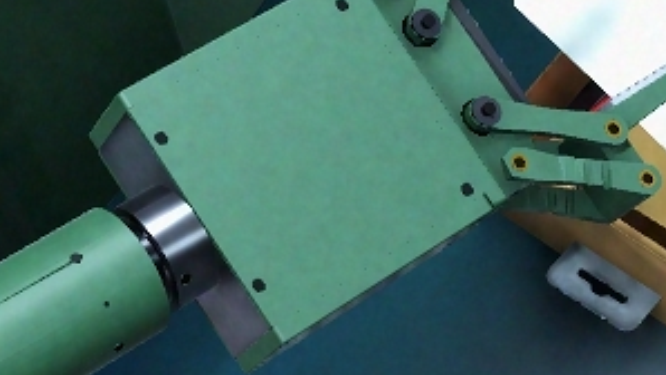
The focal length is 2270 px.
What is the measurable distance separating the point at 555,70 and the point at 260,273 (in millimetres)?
407

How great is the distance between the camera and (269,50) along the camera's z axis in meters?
0.72

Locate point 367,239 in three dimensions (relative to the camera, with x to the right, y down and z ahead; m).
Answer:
(0.011, 0.016, 0.706)

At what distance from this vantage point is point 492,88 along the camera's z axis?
2.453 ft

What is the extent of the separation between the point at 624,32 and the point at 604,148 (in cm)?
13.6

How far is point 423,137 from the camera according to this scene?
724 mm

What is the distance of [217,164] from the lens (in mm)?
697

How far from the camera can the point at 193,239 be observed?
68.9 cm

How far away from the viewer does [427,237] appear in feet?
2.34

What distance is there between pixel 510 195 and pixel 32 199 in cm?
57.5

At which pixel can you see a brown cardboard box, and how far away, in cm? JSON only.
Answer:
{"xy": [624, 266], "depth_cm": 104.4}

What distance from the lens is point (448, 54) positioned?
2.448 feet

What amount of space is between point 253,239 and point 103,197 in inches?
25.49

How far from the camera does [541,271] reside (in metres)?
1.08

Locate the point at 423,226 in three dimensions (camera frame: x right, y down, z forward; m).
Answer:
(0.028, 0.012, 0.714)

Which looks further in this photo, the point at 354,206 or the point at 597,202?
the point at 597,202
